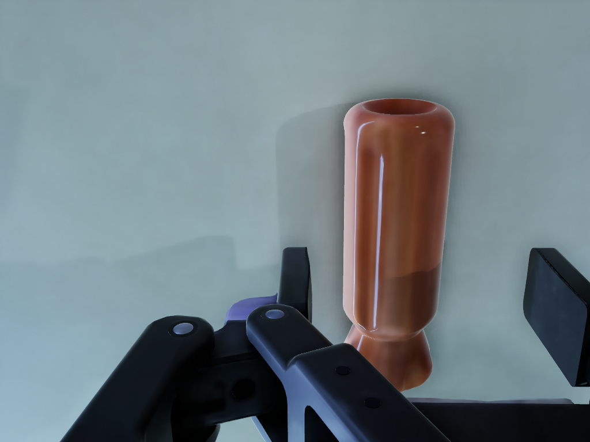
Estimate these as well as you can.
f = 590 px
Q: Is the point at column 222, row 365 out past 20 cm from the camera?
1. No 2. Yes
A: 1
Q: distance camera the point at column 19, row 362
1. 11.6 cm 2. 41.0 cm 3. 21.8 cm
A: 3
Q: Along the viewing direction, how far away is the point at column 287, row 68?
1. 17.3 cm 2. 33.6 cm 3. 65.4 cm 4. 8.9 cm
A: 1
